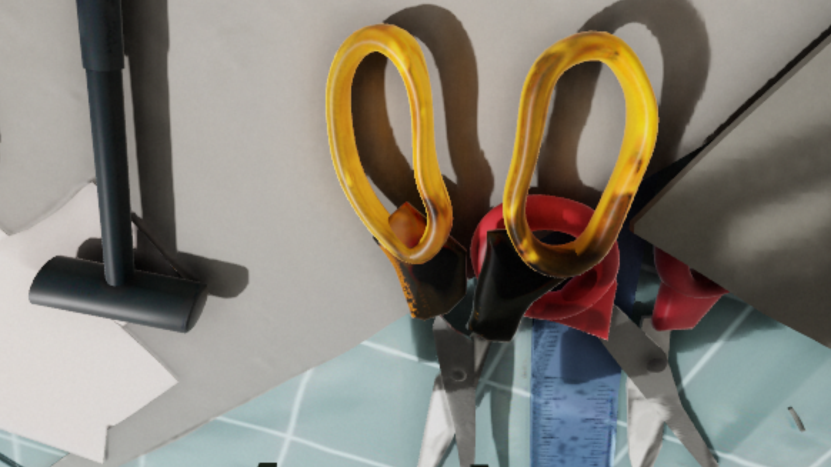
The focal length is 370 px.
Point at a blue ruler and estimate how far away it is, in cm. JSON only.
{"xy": [561, 413], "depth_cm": 13.5}
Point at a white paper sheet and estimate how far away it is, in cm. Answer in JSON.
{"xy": [20, 373], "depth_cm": 15.3}
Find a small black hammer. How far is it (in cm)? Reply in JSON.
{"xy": [89, 279], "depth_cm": 11.6}
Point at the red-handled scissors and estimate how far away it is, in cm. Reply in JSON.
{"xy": [651, 373], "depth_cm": 12.2}
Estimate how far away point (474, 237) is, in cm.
10.5
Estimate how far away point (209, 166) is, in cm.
11.3
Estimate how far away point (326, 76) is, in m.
0.100
